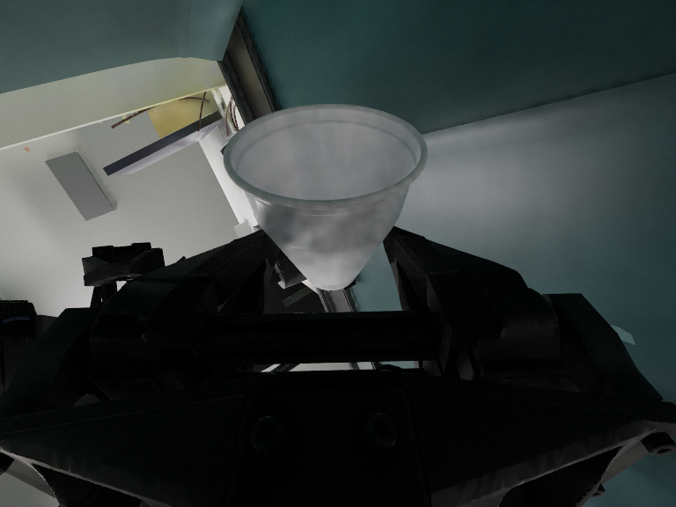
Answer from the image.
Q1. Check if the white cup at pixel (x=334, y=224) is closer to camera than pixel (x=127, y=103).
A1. Yes

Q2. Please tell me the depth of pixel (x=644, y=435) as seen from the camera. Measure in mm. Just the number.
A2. 63

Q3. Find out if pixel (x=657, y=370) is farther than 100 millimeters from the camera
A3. Yes

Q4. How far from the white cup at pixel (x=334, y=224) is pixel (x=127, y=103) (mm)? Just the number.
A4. 702

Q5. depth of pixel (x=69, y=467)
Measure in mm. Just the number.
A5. 53

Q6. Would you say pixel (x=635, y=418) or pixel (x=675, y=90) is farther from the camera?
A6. pixel (x=675, y=90)

